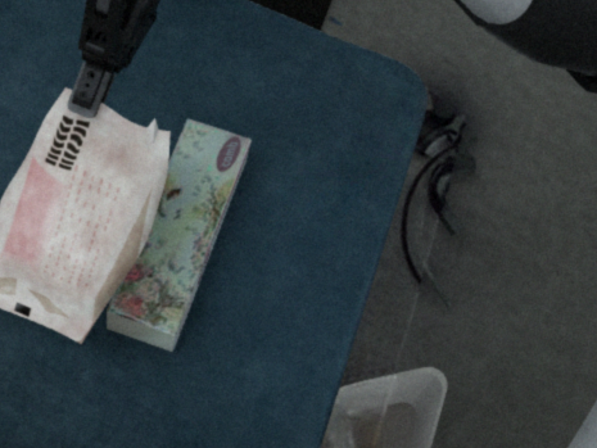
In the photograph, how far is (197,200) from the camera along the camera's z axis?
89.6 centimetres

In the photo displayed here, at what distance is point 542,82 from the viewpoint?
6.566 ft

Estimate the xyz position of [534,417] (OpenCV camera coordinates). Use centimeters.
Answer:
(38.1, 31.3, 172.2)

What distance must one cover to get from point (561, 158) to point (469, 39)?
0.942ft

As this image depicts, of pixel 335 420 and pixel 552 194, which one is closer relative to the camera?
pixel 335 420

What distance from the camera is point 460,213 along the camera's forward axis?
1.85m

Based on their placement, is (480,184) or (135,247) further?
(480,184)

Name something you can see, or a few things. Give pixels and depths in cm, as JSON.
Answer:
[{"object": "white packet", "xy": [104, 216], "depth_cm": 77.8}]

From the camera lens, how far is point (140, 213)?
78.6cm

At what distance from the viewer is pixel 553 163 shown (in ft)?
6.33

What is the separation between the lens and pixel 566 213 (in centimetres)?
189.2

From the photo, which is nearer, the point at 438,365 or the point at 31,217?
the point at 31,217

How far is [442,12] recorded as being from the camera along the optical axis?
2.03 m

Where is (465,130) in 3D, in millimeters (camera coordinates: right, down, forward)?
(301, -169, 1929)

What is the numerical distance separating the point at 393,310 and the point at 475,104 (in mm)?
443

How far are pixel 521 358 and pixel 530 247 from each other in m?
0.21

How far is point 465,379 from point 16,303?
1079 mm

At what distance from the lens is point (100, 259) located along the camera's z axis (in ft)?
2.54
